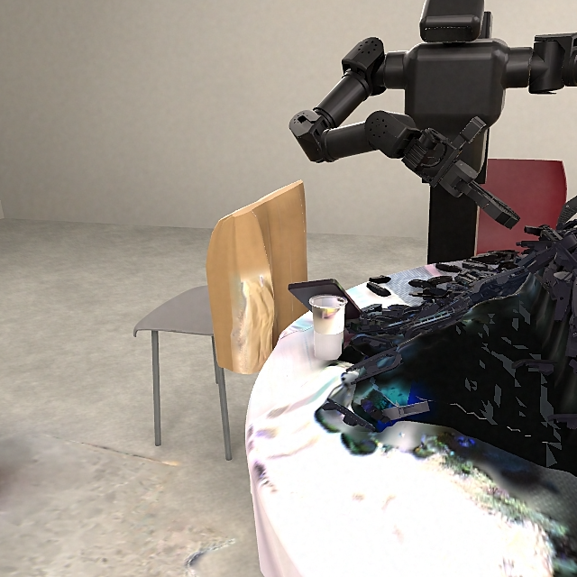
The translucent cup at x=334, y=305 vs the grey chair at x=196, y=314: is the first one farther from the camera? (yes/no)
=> no
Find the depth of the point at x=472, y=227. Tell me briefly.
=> Depth: 1.84 m.
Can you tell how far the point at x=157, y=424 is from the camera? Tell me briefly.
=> Maybe 1.97 m.
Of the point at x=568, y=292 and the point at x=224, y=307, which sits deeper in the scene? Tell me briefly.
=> My answer is the point at x=224, y=307.
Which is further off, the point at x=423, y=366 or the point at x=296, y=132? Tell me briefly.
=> Looks like the point at x=296, y=132.
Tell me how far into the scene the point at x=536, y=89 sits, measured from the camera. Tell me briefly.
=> Maybe 1.48 m.
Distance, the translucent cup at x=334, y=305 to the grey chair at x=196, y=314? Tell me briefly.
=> Just about 1.22 m.
